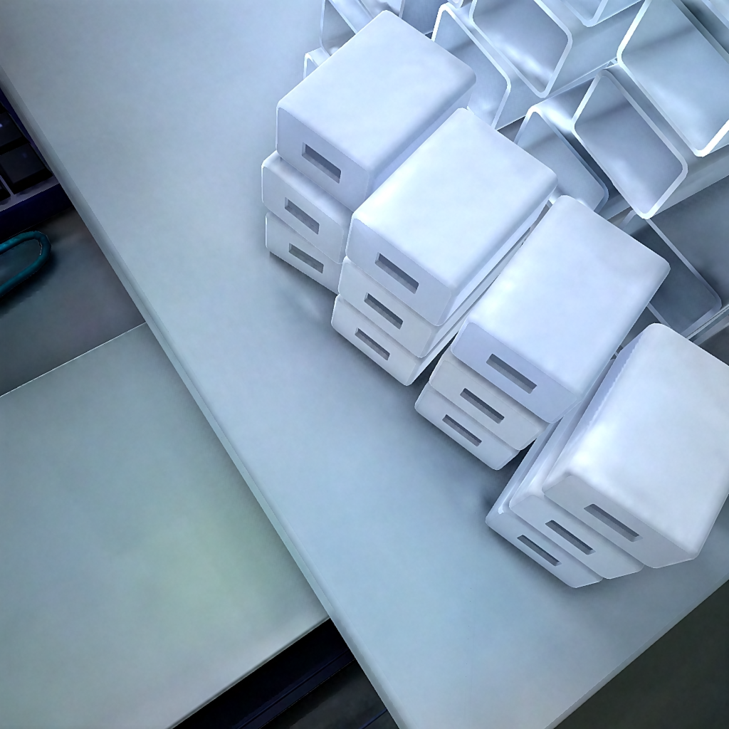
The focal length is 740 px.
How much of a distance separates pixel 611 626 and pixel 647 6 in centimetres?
16.6

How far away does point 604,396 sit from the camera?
178mm

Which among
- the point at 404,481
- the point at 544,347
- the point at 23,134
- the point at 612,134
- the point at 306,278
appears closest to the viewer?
the point at 544,347

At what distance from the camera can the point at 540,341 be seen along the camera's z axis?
0.174m

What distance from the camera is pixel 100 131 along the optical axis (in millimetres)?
262

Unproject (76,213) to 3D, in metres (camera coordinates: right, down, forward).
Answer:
(-0.126, -0.066, 0.325)

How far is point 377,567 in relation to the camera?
217 mm

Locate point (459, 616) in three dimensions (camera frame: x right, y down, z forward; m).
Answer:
(0.027, 0.073, 0.215)

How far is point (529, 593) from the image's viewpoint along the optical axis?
22.0 centimetres

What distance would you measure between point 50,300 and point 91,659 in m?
0.148

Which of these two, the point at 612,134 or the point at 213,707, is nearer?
the point at 612,134

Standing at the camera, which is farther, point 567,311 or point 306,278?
point 306,278

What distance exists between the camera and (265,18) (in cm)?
29.1

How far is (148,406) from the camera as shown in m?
0.266

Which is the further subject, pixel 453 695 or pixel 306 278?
pixel 306 278

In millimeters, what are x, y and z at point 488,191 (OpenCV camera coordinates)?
(31, -44, 188)

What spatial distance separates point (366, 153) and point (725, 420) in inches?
4.24

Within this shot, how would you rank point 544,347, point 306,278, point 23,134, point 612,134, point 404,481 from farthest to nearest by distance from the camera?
point 23,134 → point 306,278 → point 404,481 → point 612,134 → point 544,347

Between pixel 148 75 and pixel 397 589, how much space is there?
0.665 feet

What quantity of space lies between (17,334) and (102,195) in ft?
0.276

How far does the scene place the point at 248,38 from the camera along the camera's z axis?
0.940ft

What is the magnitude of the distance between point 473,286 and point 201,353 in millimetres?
92

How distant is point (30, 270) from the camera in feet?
1.000
